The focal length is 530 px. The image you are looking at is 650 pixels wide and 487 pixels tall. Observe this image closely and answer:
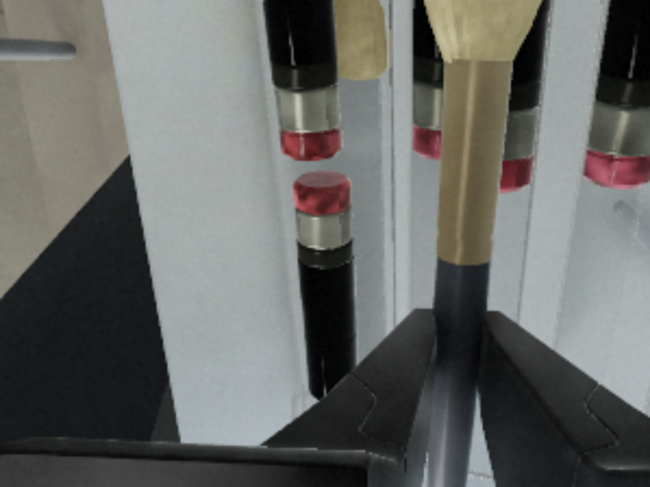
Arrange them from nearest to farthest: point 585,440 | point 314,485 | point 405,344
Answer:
point 314,485 → point 585,440 → point 405,344

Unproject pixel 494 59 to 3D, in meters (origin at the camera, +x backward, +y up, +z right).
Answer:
(-0.078, 0.028, 0.027)

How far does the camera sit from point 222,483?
0.037 metres

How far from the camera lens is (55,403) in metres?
0.353

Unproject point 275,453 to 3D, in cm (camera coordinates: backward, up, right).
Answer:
(-3.6, -1.4, -0.3)

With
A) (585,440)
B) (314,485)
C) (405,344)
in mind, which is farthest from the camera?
(405,344)

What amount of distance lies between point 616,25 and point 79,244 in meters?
0.525

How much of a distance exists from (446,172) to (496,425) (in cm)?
4.3

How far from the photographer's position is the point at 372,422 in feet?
0.203

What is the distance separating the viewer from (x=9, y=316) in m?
0.437

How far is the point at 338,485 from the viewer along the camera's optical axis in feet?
0.115

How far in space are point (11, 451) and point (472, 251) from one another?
0.069m

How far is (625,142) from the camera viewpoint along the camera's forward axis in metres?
0.113

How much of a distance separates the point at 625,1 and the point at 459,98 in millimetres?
55

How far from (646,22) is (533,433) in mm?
88

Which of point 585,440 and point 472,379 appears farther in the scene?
point 472,379

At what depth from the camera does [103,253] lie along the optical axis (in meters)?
0.529

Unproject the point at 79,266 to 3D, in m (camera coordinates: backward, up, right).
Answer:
(-0.506, -0.019, -0.206)

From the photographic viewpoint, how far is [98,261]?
0.514 metres

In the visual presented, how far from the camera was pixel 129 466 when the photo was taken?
0.037 metres

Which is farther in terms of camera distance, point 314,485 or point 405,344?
point 405,344

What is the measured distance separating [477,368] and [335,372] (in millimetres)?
92

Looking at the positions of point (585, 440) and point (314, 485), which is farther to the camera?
point (585, 440)
